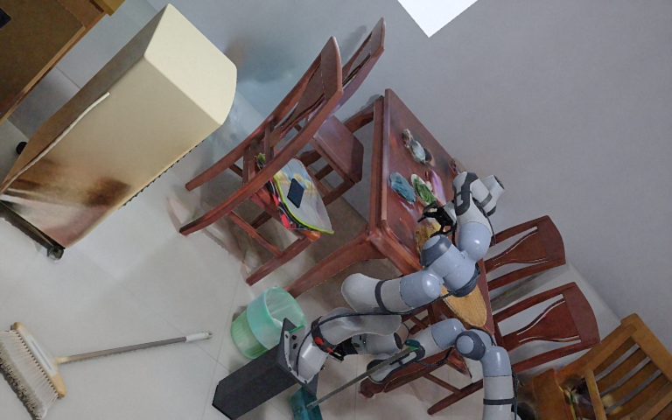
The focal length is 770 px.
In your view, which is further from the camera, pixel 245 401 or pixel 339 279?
pixel 339 279

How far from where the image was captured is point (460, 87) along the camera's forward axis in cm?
437.5

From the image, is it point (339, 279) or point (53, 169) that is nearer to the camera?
point (53, 169)

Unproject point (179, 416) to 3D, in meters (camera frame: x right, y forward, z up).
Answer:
(-0.543, 2.695, -0.717)

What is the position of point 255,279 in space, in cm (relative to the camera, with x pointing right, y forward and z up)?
(-36.0, 344.4, -30.9)

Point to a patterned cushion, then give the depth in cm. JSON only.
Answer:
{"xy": [316, 213], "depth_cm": 333.0}

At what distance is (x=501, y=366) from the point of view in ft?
9.601

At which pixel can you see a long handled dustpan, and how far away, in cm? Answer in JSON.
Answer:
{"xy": [310, 411], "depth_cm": 315.1}

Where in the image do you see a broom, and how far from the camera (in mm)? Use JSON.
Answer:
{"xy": [27, 365], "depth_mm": 2273}

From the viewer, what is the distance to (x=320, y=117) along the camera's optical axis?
2.897 meters

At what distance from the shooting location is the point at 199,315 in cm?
308.4

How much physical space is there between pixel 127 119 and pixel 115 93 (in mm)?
90

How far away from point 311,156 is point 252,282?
117.6cm

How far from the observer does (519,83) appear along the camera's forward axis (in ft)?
14.232

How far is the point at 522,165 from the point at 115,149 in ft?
9.455

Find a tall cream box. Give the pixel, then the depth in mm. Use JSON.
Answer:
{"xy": [175, 59], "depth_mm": 2299}

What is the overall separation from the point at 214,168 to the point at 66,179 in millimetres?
1054

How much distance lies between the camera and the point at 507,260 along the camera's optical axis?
434.4cm

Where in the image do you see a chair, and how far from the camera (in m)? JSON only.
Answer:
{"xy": [575, 321], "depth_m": 3.897}

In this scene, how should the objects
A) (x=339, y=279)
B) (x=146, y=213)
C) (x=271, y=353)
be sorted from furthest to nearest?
(x=339, y=279), (x=146, y=213), (x=271, y=353)

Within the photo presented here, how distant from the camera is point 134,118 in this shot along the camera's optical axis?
2.298 meters

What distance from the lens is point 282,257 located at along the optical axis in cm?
335.5
